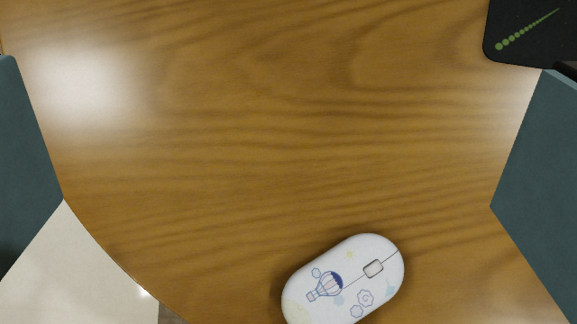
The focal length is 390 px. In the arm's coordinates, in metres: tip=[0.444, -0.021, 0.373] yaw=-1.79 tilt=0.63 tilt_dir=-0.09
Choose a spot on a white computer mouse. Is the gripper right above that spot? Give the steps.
White computer mouse: pixel (360, 291)
Spot straight below the gripper: (309, 175)
Gap right in the picture ~ 0.043 m
Gap up in the picture ~ -0.092 m
Picture right, in the arm's axes = (cos(yaw), sin(yaw)) = (cos(-1.79), sin(-1.79)) = (-0.217, -0.976)
Picture up, in the arm's axes = (-sin(yaw), cos(yaw)) = (0.976, -0.217)
Move = gap right * picture right + gap up * picture up = 0.043 * (-0.217, -0.976) + (-0.092) * (0.976, -0.217) = (-0.099, -0.022) m
Target = tip + move = (0.444, -0.021) + (-0.099, -0.022) = (0.345, -0.043) m
Distance to move = sqrt((-0.099)**2 + (-0.022)**2) = 0.101 m
Lined up (within 0.02 m)? 0.101 >= 0.02, so no
